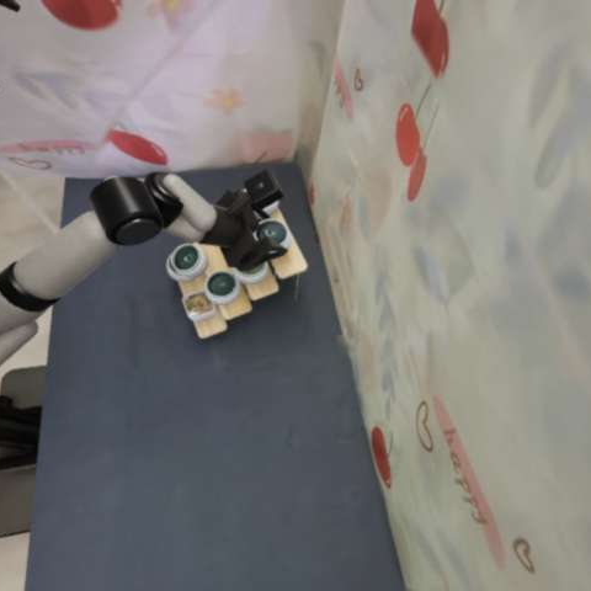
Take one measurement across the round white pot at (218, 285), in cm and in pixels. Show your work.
Physical size ≈ 6.6 cm
Edges: (209, 275), (234, 300)
Size in pixels = sqrt((234 - 209)^2 + (300 - 275)^2) = 35 px
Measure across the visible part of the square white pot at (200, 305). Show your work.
Physical size ≈ 5.7 cm
Edges: (195, 293), (204, 321)
Size in pixels = sqrt((204 - 195)^2 + (321 - 293)^2) = 29 px
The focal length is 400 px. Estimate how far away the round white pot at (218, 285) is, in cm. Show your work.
Distance from the camera = focal length * physical size / size in pixels = 400 * 6.6 / 35 = 75.4 cm
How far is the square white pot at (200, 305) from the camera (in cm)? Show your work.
Distance from the camera = focal length * physical size / size in pixels = 400 * 5.7 / 29 = 78.6 cm
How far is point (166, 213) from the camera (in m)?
0.514
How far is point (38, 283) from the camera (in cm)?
47.1
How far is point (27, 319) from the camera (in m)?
0.499
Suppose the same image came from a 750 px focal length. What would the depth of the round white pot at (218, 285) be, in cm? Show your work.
Distance from the camera = focal length * physical size / size in pixels = 750 * 6.6 / 35 = 141.4 cm
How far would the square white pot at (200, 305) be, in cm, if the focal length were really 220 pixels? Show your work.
Distance from the camera = focal length * physical size / size in pixels = 220 * 5.7 / 29 = 43.2 cm
